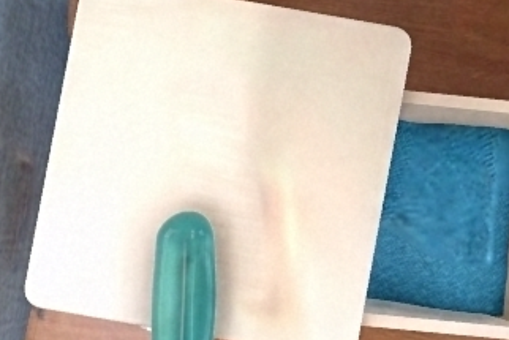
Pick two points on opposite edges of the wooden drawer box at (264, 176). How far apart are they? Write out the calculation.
Actual size: about 14.7 cm
Edges: (52, 138), (383, 198)
Size in pixels = sqrt((383 - 52)^2 + (198 - 138)^2) = 336 px
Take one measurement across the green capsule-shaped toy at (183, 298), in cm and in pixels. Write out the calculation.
Actual size: about 2.4 cm
Edges: (152, 298), (216, 298)
Size in pixels = 216 - 152 = 64 px
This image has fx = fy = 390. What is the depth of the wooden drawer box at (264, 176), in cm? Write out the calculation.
Depth = focal length * actual size / size in pixels = 390 * 14.7 / 336 = 17.1 cm
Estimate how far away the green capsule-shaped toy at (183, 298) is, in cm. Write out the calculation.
Depth = focal length * actual size / size in pixels = 390 * 2.4 / 64 = 14.6 cm
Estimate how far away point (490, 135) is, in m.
0.21
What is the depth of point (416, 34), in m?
0.27
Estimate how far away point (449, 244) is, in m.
0.21
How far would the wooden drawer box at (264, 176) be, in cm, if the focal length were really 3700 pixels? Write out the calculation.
Depth = focal length * actual size / size in pixels = 3700 * 14.7 / 336 = 161.9 cm
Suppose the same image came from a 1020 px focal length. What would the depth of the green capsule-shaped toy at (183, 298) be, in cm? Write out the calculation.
Depth = focal length * actual size / size in pixels = 1020 * 2.4 / 64 = 38.2 cm
